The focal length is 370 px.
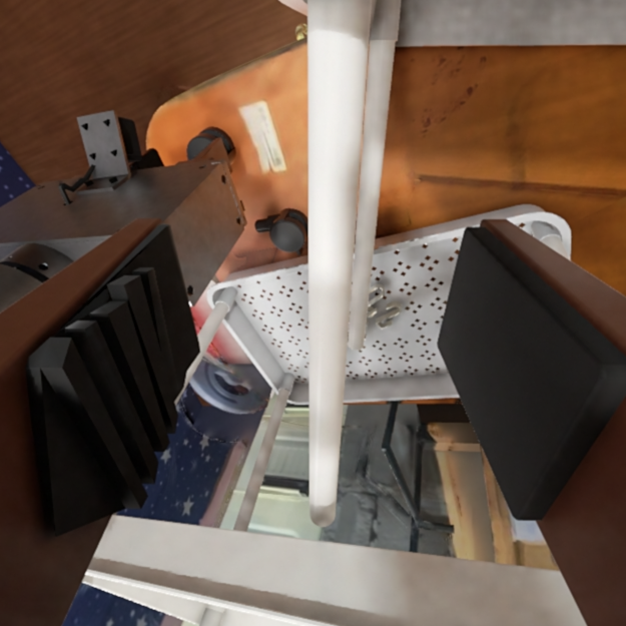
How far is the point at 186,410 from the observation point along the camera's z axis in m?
1.89

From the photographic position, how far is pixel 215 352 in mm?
905

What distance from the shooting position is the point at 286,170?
34.1cm

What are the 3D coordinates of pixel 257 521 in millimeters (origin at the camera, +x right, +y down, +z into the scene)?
(-114, 433, 753)

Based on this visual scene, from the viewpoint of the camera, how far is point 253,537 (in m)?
0.19

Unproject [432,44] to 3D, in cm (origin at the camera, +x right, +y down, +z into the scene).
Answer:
(8.1, -18.2, 25.1)

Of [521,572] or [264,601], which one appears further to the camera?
[264,601]

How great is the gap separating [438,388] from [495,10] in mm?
379

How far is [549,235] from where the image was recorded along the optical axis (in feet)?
0.97

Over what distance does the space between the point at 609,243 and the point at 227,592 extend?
0.39 meters

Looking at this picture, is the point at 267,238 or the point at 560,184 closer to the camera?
the point at 560,184

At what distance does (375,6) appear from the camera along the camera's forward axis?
22.0 centimetres

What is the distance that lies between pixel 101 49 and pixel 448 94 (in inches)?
38.65

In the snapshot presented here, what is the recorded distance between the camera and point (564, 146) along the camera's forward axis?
28.1 centimetres

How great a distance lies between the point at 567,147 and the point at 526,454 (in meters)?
0.33

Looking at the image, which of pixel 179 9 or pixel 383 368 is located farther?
pixel 179 9

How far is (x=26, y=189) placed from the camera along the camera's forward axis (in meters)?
1.18

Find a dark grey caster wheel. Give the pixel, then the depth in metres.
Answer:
(295, 225), 0.348 metres
